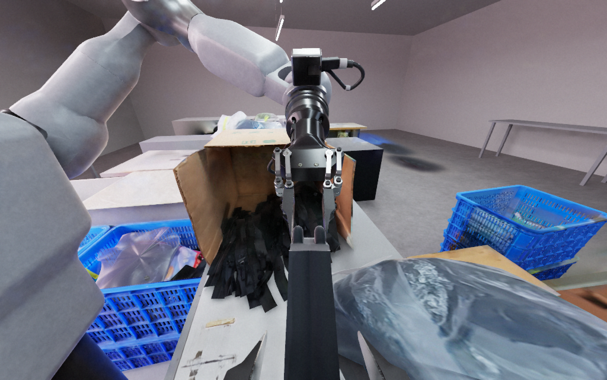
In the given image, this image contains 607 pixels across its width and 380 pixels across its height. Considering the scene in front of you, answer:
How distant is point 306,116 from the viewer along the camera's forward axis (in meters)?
0.273

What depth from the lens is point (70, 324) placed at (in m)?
0.318

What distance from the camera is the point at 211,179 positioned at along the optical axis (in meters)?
0.616

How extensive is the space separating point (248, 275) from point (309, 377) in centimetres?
41.0

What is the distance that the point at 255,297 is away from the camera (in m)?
0.458

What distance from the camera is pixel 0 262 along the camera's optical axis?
0.230m

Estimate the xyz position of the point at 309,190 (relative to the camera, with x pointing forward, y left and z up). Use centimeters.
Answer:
(68.6, -2.2, -0.1)

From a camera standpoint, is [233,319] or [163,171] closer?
[233,319]

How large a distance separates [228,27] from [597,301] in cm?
102.4

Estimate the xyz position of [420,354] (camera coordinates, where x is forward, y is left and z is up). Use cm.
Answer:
(24.3, -14.9, -21.0)

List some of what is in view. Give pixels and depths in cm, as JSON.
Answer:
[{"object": "blue plastic crate", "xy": [170, 317], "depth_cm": 74.3}, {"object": "black strip", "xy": [310, 345], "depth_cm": 11.4}]

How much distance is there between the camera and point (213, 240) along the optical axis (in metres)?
0.594

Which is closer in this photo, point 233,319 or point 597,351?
point 597,351

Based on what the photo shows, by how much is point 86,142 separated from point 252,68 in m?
0.346

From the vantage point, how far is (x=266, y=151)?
86.7 cm

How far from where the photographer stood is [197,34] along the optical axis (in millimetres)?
339

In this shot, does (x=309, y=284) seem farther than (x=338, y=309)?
No

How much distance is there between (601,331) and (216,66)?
2.506 feet
